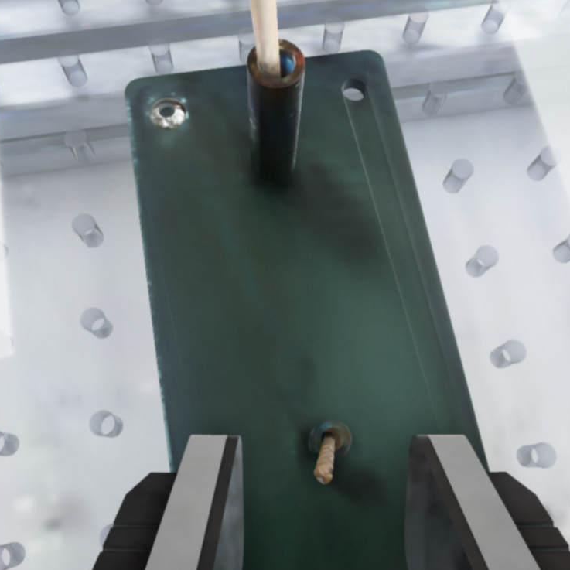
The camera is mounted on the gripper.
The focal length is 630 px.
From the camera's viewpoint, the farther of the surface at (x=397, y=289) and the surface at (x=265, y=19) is the surface at (x=397, y=289).
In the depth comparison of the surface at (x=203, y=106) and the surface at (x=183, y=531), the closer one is the surface at (x=183, y=531).
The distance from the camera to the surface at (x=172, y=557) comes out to 6 centimetres.
